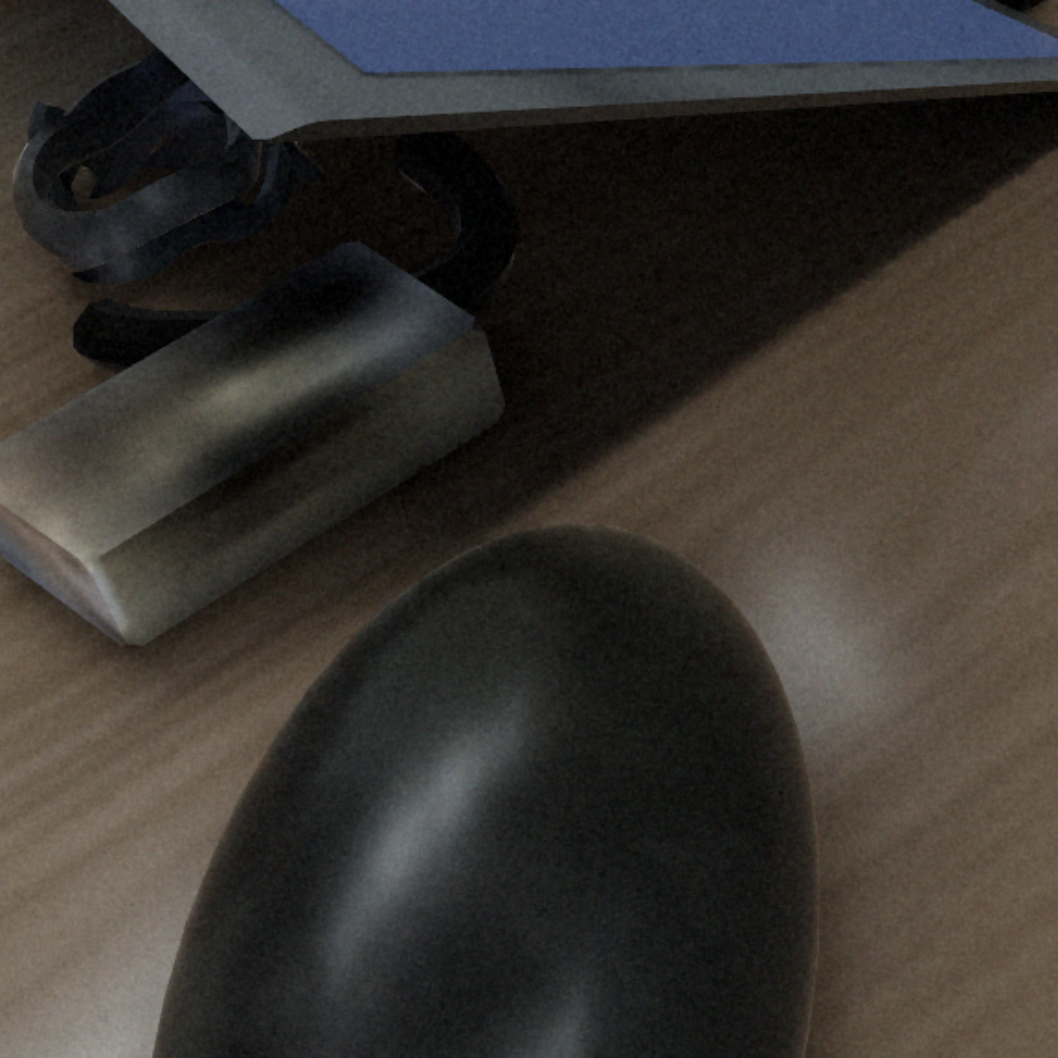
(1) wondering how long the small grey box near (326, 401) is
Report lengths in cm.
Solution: 7.8
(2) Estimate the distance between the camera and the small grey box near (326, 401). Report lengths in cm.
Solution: 27.1
